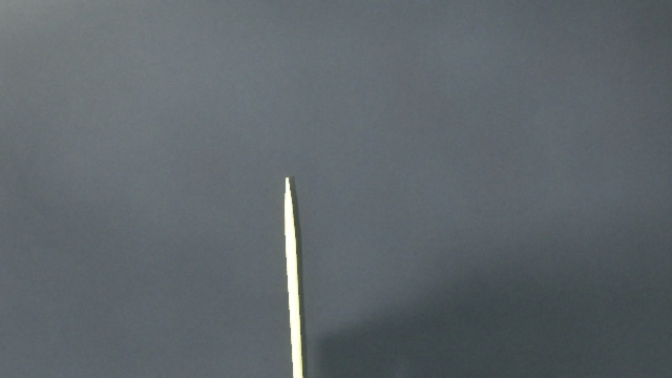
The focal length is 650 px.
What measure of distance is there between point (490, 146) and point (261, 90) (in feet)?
0.113

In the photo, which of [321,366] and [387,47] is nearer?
[387,47]

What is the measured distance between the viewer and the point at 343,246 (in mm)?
103

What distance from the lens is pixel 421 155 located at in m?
0.096

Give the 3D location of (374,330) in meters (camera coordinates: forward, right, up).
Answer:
(0.111, 0.007, -0.024)

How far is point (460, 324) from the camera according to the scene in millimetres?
110

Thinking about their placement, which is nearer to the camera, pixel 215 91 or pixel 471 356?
pixel 215 91

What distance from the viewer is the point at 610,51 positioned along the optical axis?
8.9 cm

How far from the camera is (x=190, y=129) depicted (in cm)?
9.4

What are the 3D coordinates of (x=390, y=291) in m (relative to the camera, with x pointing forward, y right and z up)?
(0.107, 0.009, -0.017)

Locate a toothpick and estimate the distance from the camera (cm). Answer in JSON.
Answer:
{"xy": [291, 278], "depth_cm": 10.3}

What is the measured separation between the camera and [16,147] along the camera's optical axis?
9.5cm

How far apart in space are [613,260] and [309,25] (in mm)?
61

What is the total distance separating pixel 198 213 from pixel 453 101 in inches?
1.65

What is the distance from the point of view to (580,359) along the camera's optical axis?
0.373 feet

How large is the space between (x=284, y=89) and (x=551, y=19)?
3.8 centimetres

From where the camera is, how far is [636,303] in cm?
10.8
